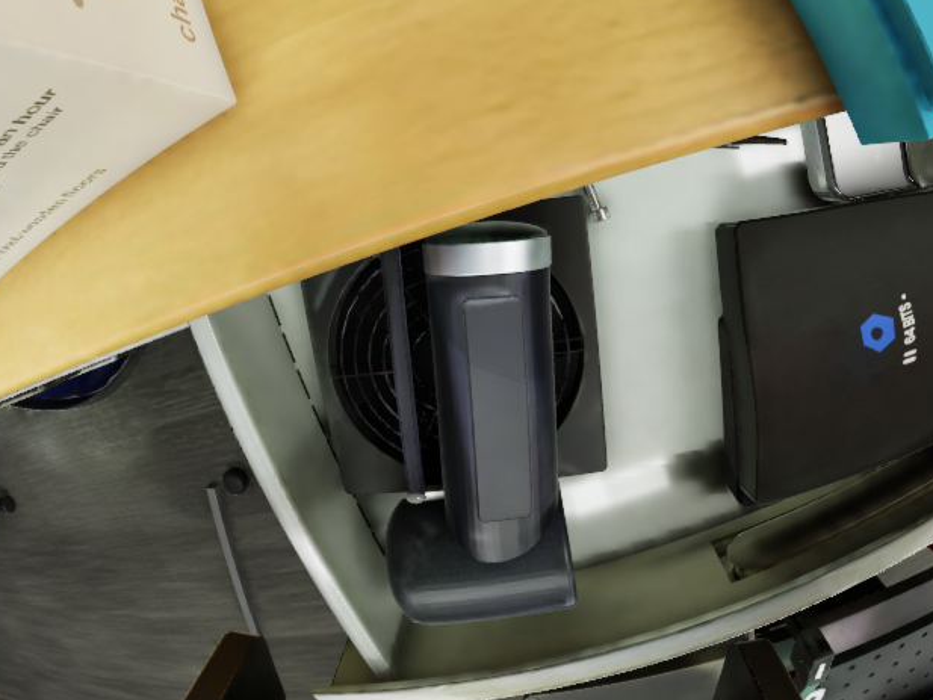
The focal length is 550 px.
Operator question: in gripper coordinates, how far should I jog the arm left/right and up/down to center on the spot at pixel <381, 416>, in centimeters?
5.9 cm to the left / 1.9 cm down.
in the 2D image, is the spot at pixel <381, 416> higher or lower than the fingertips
Higher.
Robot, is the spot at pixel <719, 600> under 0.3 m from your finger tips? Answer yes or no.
Yes.
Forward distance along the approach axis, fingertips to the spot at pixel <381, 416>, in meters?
0.162 m.
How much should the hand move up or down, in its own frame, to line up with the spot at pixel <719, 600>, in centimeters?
9.4 cm down.
